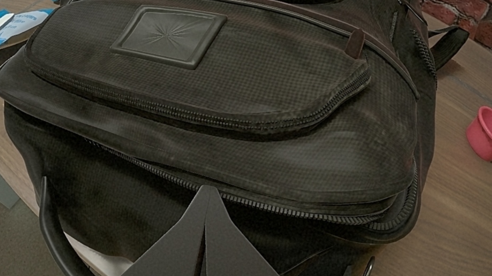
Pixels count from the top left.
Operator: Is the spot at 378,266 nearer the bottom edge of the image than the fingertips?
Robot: Yes.
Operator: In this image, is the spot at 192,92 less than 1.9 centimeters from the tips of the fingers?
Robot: No.
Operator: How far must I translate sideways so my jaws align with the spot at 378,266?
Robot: Right by 13.7 centimeters.
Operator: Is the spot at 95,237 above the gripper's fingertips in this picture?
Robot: No.
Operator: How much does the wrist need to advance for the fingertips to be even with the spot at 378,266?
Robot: 2.0 centimeters.
